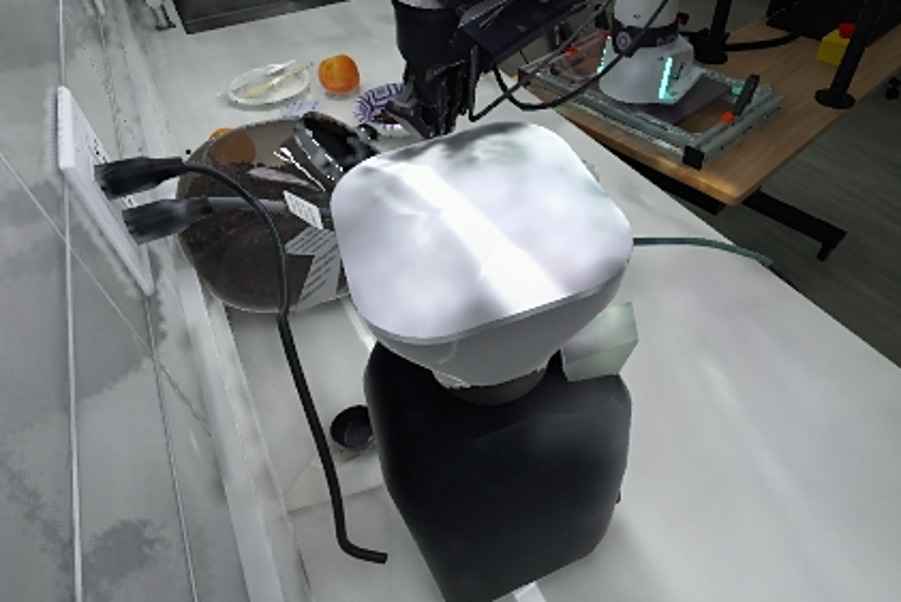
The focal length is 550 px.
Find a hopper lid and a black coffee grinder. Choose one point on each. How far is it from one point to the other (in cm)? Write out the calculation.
Hopper lid: pixel (416, 243), depth ~ 22.5 cm
Black coffee grinder: pixel (514, 403), depth ~ 29.6 cm
Difference across the image ~ 9.7 cm
Depth difference = 29.6 - 22.5 = 7.1 cm
Straight-line distance = sqrt(difference across the image**2 + depth difference**2) = sqrt(9.7**2 + 7.1**2) = 12.0 cm
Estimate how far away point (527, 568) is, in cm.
40.1
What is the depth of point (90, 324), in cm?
26.9
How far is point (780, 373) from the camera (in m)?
0.571
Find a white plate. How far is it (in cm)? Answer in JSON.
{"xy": [298, 84], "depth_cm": 105.6}
